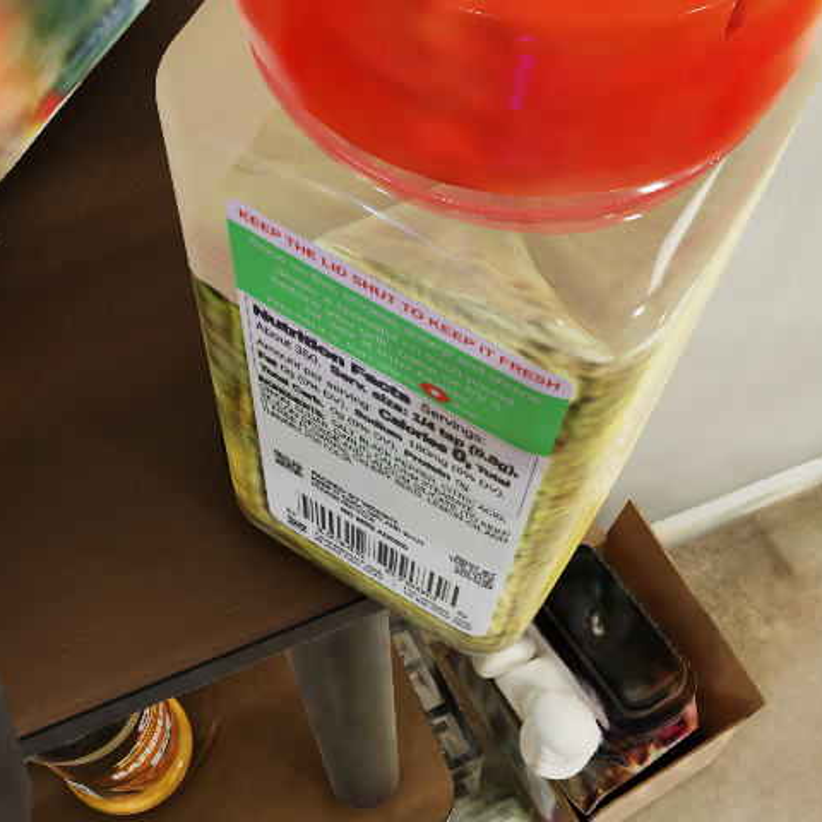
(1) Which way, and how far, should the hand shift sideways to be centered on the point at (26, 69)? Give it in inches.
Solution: left 3.1 inches
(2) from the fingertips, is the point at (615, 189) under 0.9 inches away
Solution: no
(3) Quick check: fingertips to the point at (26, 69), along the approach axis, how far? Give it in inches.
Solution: 5.6 inches
